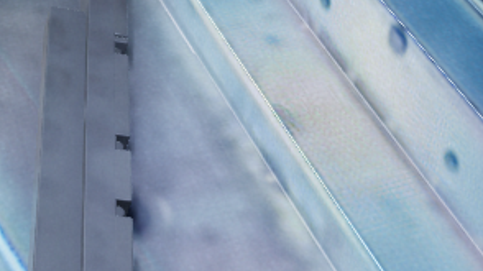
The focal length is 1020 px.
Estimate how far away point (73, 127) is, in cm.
25.7
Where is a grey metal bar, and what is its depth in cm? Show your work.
Position in the image: (73, 174)
Edges: (36, 137), (129, 137)
Size in pixels = 129 − 36 = 93 px
True size ≈ 2.3 cm
Depth = focal length × true size / size in pixels = 1020 × 2.3 / 93 = 25.2 cm
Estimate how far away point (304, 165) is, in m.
0.26
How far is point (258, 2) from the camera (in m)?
0.30
